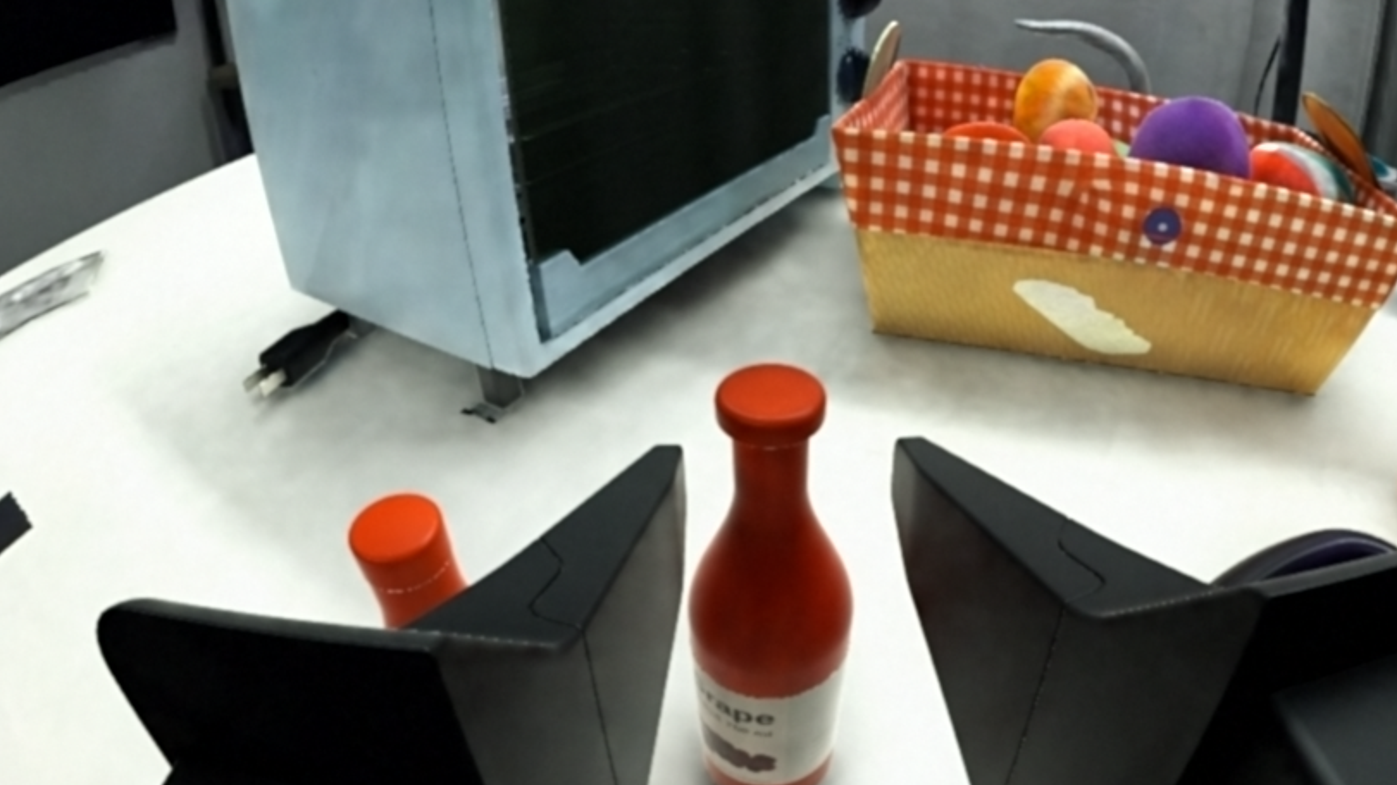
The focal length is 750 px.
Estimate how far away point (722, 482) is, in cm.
25.7
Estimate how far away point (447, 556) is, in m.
0.129
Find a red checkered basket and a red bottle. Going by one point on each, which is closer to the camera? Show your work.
Red checkered basket: at (934, 260), depth ≈ 30.3 cm
Red bottle: at (786, 679), depth ≈ 12.4 cm
Comparison: 12.4 < 30.3
Answer: red bottle
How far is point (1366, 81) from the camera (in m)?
0.735
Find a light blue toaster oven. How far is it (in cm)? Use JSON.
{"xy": [703, 40], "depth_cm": 30.0}
